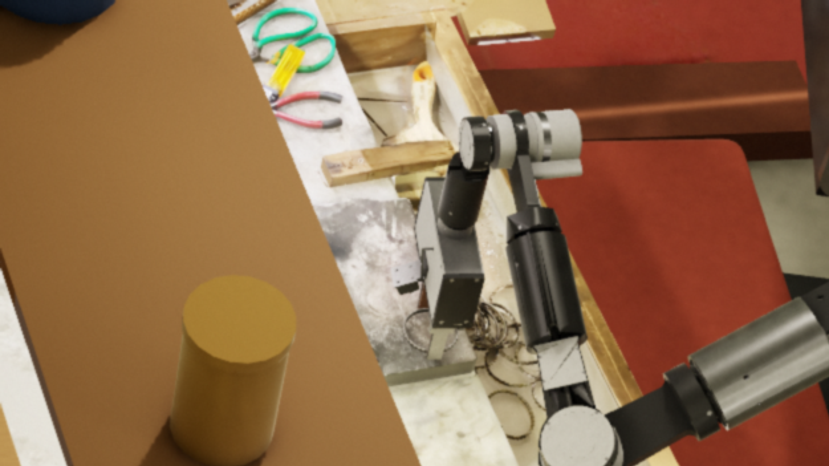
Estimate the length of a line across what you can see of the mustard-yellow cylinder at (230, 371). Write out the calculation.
True size ≈ 7.9 cm
Endpoints: (177, 365), (283, 377)
Apparent size = √((283 - 177)² + (377 - 365)²) = 107 px
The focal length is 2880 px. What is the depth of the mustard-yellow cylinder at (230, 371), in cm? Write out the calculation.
Depth = focal length · true size / apparent size = 2880 · 7.9 / 107 = 212.6 cm
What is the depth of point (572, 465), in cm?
282.4
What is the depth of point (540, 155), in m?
2.934
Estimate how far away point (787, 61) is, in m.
4.600
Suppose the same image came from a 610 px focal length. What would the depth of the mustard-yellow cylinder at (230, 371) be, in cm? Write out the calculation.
Depth = focal length · true size / apparent size = 610 · 7.9 / 107 = 45.0 cm
